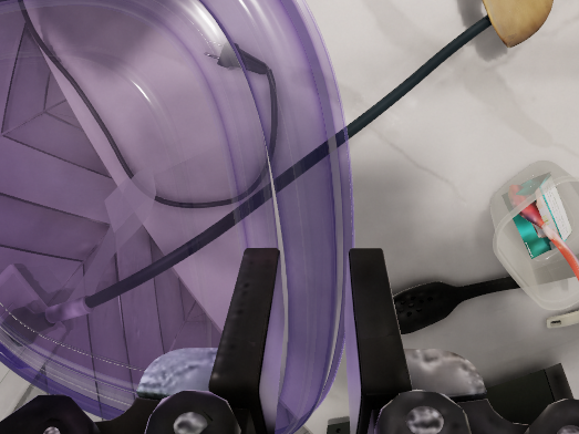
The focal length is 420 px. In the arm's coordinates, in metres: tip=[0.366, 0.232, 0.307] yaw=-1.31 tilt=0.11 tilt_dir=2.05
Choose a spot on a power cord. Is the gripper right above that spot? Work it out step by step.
Power cord: at (435, 61)
Going straight down, the gripper lands at: (354, 52)
Error right in the image ≈ 0.060 m
Error up in the image ≈ 0.009 m (measured in the arm's xy plane; from this camera angle, the point appears below the landing spot)
Image right, in the arm's axes = (cos(yaw), sin(yaw)) = (cos(-1.31), sin(-1.31)) = (0.258, -0.966)
Image up, in the arm's axes = (-sin(yaw), cos(yaw)) = (0.966, 0.258)
Move = error right · image right + error up · image up = 0.060 · (0.258, -0.966) + 0.009 · (0.966, 0.258) = (0.024, -0.056) m
Goal = tip + move = (0.366, 0.232) + (0.024, -0.056) = (0.390, 0.176) m
Length of the move = √(0.024² + (-0.056)²) = 0.061 m
Lined up (within 0.02 m)? 0.061 ≥ 0.02, so no
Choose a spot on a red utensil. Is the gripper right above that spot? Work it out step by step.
Red utensil: at (528, 212)
Going straight down, the gripper lands at: (354, 52)
Error right in the image ≈ 0.180 m
Error up in the image ≈ -0.141 m
Image right, in the arm's axes = (cos(yaw), sin(yaw)) = (cos(-1.31), sin(-1.31)) = (0.258, -0.966)
Image up, in the arm's axes = (-sin(yaw), cos(yaw)) = (0.966, 0.258)
Move = error right · image right + error up · image up = 0.180 · (0.258, -0.966) + (-0.141) · (0.966, 0.258) = (-0.090, -0.210) m
Goal = tip + move = (0.366, 0.232) + (-0.090, -0.210) = (0.276, 0.022) m
Length of the move = √((-0.090)² + (-0.210)²) = 0.228 m
Lined up (within 0.02 m)? 0.228 ≥ 0.02, so no
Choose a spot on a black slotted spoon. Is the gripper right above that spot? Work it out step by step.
Black slotted spoon: at (431, 311)
Going straight down, the gripper lands at: (354, 52)
Error right in the image ≈ 0.102 m
Error up in the image ≈ -0.295 m
Image right, in the arm's axes = (cos(yaw), sin(yaw)) = (cos(-1.31), sin(-1.31)) = (0.258, -0.966)
Image up, in the arm's axes = (-sin(yaw), cos(yaw)) = (0.966, 0.258)
Move = error right · image right + error up · image up = 0.102 · (0.258, -0.966) + (-0.295) · (0.966, 0.258) = (-0.259, -0.175) m
Goal = tip + move = (0.366, 0.232) + (-0.259, -0.175) = (0.107, 0.057) m
Length of the move = √((-0.259)² + (-0.175)²) = 0.313 m
Lined up (within 0.02 m)? 0.313 ≥ 0.02, so no
